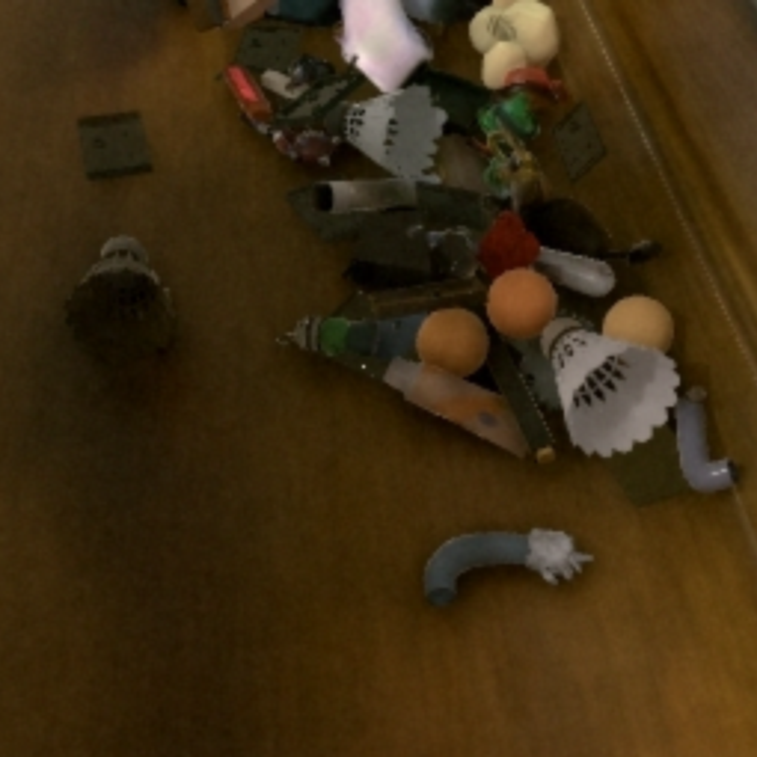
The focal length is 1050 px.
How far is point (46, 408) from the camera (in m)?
0.544
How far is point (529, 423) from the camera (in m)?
0.531
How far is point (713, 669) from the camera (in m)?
0.470
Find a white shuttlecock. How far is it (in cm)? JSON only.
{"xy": [565, 351], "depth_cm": 54.0}
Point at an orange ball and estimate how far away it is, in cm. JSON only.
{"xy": [458, 354], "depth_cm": 54.9}
